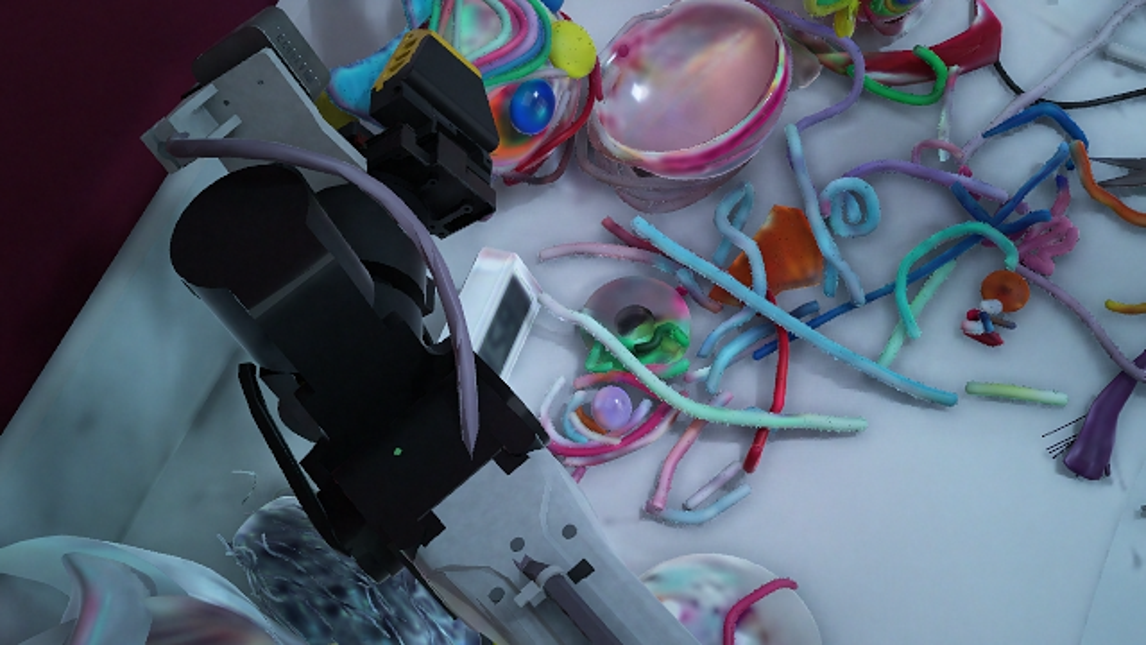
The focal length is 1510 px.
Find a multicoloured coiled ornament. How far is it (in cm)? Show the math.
Location: (615, 402)
Endpoints: (605, 372), (614, 458)
Size in the image = √((614 − 605)² + (458 − 372)²) = 86 px
Actual size ≈ 4.3 cm
Depth = focal length × actual size / size in the image = 1510 × 4.3 / 86 = 75.5 cm
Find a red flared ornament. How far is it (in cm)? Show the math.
Location: (974, 47)
Endpoints: (947, 69), (997, 19)
Size in the image = √((997 − 947)² + (69 − 19)²) = 71 px
Actual size ≈ 3.9 cm
Depth = focal length × actual size / size in the image = 1510 × 3.9 / 71 = 82.9 cm
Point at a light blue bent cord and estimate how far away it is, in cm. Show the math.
Location: (744, 339)
Endpoints: (705, 382), (765, 322)
Size in the image = √((765 − 705)² + (382 − 322)²) = 85 px
Actual size ≈ 4.3 cm
Depth = focal length × actual size / size in the image = 1510 × 4.3 / 85 = 76.4 cm
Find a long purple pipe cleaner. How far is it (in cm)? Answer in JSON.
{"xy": [792, 22], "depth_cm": 78.0}
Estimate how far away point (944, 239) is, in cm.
74.3
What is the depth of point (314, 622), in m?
0.695
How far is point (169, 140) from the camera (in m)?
0.587
